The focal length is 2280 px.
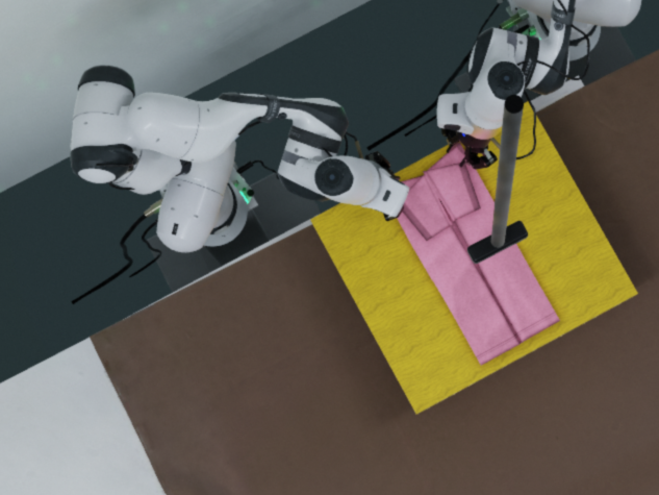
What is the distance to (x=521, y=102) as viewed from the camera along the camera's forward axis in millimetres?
2585

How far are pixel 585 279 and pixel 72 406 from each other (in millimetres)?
1064

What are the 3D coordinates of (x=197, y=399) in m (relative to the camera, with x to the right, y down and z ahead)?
(-0.267, 0.307, 4.599)

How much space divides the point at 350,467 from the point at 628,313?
636 mm

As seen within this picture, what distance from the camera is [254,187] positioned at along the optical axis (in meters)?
5.396

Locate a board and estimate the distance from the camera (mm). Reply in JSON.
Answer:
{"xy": [578, 273], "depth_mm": 4485}

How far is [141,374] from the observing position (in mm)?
4612

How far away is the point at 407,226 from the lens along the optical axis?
4.508 meters

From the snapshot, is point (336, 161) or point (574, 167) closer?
point (336, 161)

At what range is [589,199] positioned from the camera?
460.9 centimetres

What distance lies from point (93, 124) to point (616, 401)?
47.87 inches

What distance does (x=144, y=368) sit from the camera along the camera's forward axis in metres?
4.614

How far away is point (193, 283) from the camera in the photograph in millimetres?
4632

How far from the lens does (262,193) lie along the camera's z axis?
539.3 centimetres

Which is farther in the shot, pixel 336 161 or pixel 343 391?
pixel 343 391

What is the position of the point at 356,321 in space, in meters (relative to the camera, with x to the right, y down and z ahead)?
(0.055, 0.149, 4.602)

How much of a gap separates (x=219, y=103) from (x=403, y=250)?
0.570 metres
